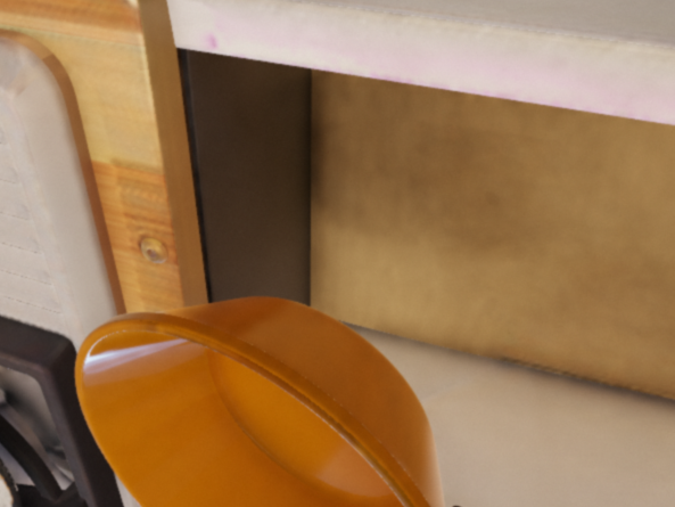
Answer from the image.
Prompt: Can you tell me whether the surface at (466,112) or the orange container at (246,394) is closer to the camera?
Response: The orange container at (246,394).

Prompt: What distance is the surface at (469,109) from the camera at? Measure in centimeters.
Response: 20.5 cm.

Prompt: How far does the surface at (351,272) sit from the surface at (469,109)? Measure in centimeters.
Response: 8.6 cm.

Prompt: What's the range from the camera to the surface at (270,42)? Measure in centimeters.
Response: 12.6 cm.

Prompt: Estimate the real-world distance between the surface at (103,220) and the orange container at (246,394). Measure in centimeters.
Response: 5.5 cm.

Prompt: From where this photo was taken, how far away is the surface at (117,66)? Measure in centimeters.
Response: 12.8 cm.

